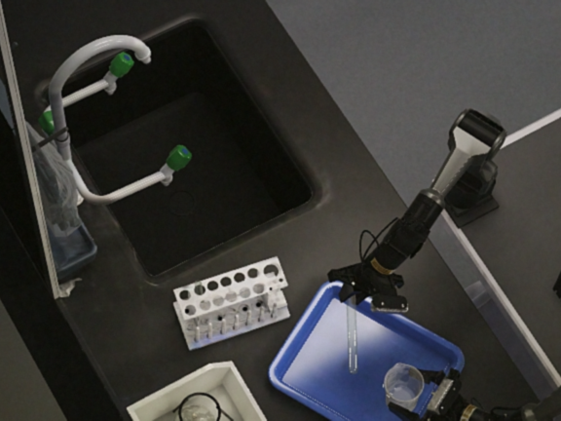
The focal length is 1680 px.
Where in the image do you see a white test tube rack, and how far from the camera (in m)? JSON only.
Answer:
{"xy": [205, 329], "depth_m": 3.502}

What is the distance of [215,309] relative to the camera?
3.422 m

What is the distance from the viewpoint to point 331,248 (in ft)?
11.818

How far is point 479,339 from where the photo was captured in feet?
11.574

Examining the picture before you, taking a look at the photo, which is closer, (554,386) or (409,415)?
(409,415)

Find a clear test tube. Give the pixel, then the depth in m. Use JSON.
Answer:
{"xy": [352, 347], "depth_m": 3.313}

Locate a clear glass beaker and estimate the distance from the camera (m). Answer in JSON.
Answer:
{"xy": [407, 385], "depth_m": 3.395}

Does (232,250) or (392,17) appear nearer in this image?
(232,250)

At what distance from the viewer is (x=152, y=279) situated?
11.671 ft

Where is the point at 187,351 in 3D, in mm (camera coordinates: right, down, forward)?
(-193, 292, 3490)

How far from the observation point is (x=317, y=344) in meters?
3.506

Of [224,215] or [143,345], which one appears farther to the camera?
[224,215]

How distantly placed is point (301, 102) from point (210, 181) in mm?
380

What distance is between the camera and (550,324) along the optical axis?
354.0 centimetres

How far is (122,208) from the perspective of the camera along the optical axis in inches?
156.39

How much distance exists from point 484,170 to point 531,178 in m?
0.245

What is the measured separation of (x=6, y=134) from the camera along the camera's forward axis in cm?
300.4

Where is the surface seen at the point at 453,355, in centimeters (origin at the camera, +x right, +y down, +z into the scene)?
(35.8, 29.9, 348.2)

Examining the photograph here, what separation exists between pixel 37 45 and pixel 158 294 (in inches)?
26.23

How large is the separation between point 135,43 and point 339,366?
81.2cm
